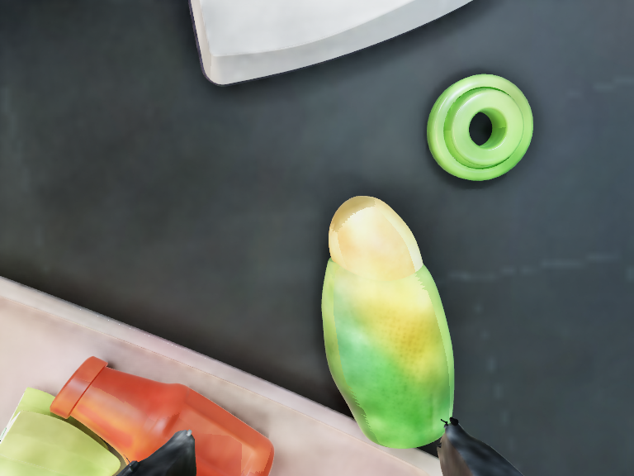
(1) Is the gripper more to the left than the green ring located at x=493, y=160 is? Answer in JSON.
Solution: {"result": true}
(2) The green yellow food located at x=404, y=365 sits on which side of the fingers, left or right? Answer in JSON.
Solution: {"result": "right"}
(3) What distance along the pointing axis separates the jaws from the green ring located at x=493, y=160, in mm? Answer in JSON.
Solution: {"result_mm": 66}
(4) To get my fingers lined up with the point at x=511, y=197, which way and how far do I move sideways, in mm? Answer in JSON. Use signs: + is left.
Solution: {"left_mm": -70}
